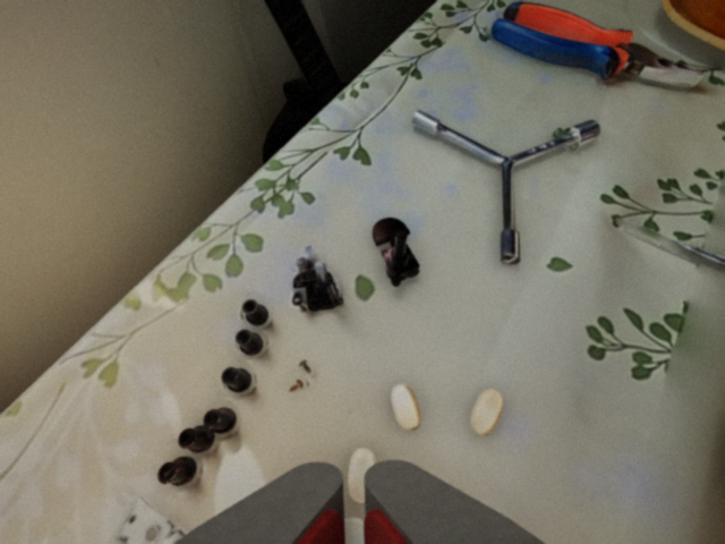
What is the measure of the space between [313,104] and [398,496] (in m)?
0.55

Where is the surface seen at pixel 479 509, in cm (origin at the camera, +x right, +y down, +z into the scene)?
(3.1, 6.3, 9.2)

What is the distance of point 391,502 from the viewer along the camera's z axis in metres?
0.10

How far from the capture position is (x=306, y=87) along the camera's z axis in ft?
1.72

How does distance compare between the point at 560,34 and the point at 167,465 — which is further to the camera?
the point at 560,34

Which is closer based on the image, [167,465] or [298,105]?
[167,465]

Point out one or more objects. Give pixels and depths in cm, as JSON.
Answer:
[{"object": "black bushing", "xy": [254, 316], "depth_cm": 17.2}, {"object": "black tuning peg", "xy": [316, 300], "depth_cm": 17.5}]

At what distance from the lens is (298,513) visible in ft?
0.30

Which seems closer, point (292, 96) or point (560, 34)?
point (560, 34)

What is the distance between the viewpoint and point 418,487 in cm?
10.1

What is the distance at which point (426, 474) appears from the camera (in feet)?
0.35

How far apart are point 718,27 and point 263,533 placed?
1.363 feet

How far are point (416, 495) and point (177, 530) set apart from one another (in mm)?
107

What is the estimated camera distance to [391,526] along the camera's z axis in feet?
0.29

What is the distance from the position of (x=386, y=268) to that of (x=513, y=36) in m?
0.23

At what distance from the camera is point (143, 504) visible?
0.14 metres

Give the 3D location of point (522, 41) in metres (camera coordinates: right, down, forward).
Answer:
(0.126, -0.182, 0.271)

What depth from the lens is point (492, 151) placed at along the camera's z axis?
22.3 cm
